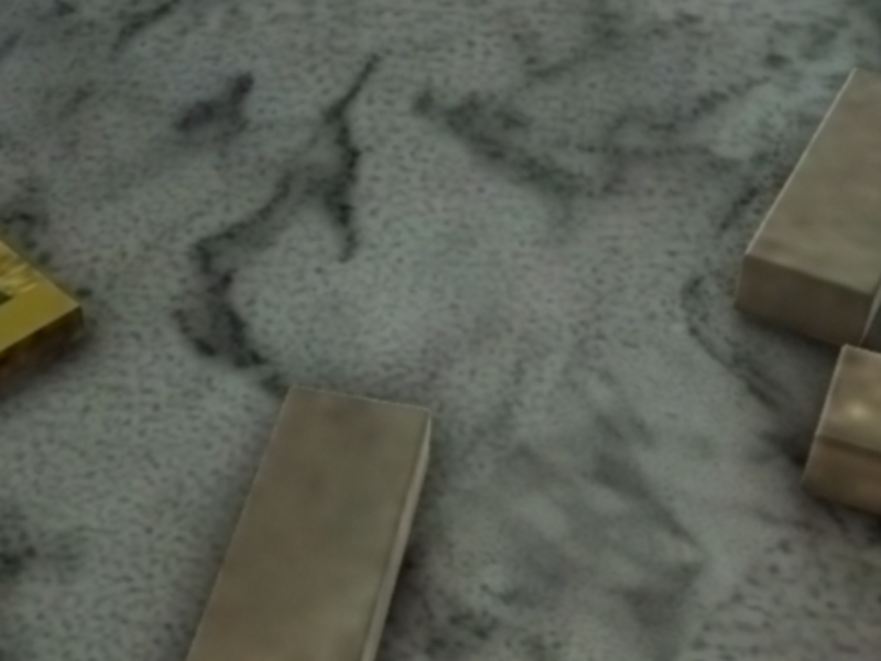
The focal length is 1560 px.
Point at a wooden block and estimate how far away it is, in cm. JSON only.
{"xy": [334, 555], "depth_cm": 24.6}
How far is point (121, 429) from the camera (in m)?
0.287
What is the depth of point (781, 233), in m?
0.305
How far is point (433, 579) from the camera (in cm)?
26.2
